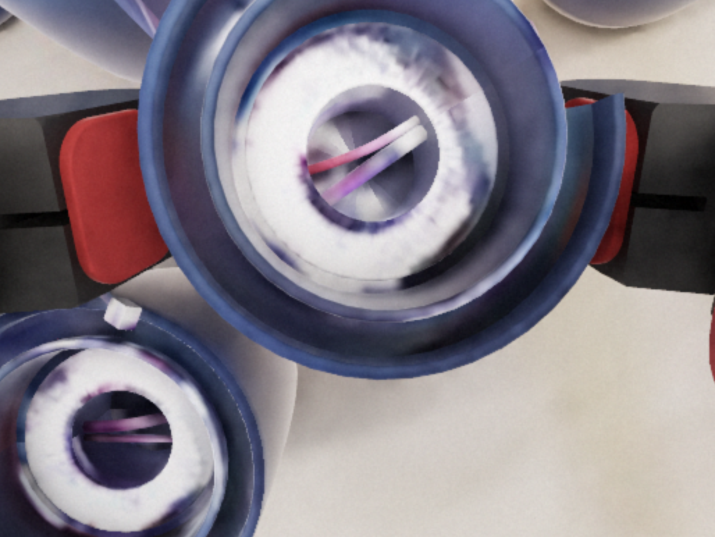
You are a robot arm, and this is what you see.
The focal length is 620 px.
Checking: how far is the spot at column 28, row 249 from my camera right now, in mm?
around 119 mm
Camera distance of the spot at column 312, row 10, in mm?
around 125 mm
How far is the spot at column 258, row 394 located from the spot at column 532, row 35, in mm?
around 106 mm
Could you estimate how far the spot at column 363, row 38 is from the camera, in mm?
around 131 mm
